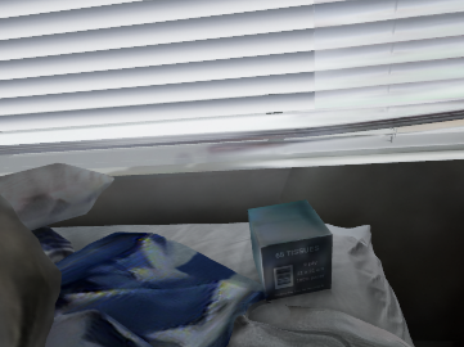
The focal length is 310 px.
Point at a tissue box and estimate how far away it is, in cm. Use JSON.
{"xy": [298, 248], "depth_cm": 47.5}
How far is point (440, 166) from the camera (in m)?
0.795
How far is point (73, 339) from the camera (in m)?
0.362
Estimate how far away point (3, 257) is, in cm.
27.5
